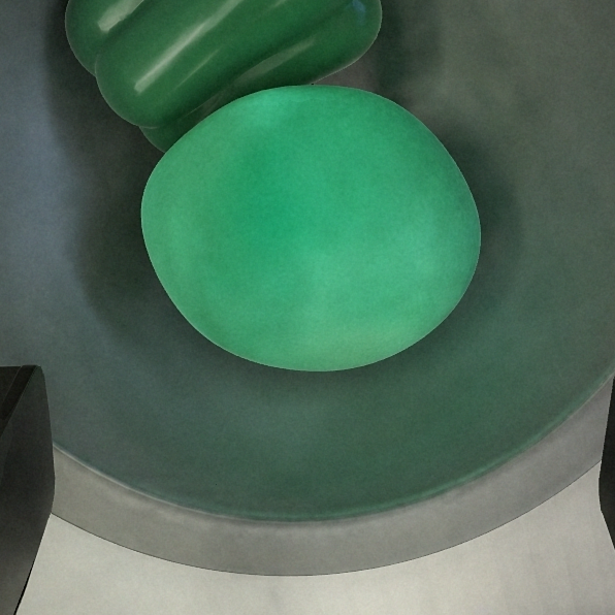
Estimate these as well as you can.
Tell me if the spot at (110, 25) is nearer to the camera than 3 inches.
Nope.
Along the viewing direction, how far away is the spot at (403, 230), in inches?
About 6.5 inches from the camera.
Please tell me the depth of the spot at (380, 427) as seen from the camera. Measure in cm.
Looks like 20.1 centimetres.
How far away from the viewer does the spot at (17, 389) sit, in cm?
Close to 10.9 centimetres.
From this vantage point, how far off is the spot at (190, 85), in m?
That's 0.173 metres.
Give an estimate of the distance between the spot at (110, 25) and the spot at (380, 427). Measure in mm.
It's about 100 millimetres.
